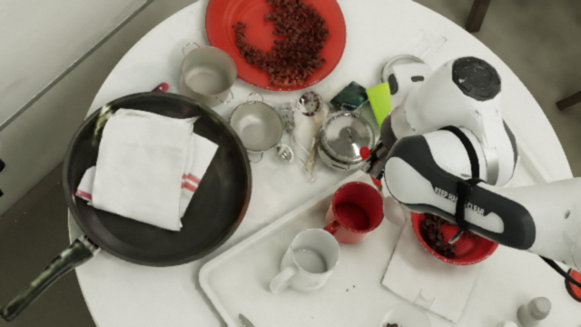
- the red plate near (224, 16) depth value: 2.16 m.
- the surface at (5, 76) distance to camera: 2.04 m.
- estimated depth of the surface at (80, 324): 2.65 m.
